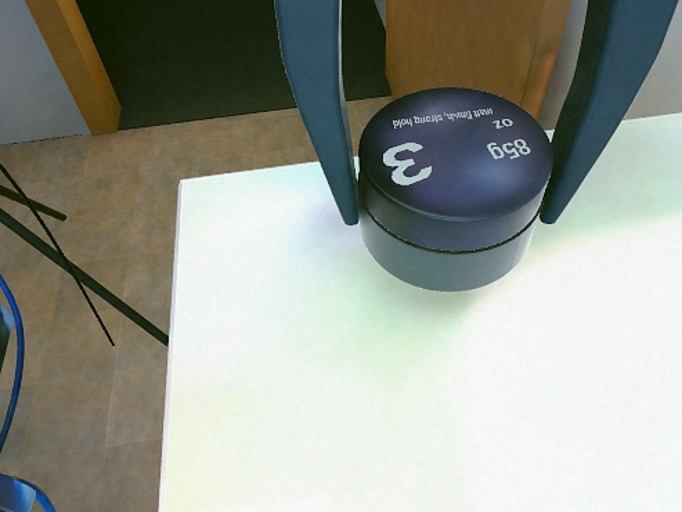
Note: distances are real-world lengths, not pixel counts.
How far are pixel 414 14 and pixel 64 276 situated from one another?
1.088m

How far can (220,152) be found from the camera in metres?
1.675

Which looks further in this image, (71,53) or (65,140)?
(65,140)

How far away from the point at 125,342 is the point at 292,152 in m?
0.727

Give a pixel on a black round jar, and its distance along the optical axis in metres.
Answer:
(406, 263), 0.213 metres

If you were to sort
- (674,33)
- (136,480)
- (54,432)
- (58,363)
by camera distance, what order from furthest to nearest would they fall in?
(58,363)
(54,432)
(136,480)
(674,33)

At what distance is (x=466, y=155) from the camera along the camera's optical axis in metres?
0.203

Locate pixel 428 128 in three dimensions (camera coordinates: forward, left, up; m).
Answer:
(0.213, -0.034, 0.049)

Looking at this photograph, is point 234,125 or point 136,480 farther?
point 234,125

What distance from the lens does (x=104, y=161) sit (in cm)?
167.7

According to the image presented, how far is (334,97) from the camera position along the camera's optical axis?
18.8cm

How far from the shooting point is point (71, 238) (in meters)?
1.486

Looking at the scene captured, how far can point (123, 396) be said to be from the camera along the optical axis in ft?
3.912

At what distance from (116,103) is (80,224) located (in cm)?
49.7

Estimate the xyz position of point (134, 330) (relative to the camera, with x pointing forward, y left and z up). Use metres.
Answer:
(1.296, 0.482, -0.173)

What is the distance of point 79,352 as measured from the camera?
4.153 feet

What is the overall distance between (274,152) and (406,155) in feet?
4.924

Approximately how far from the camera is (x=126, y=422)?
115.5 cm
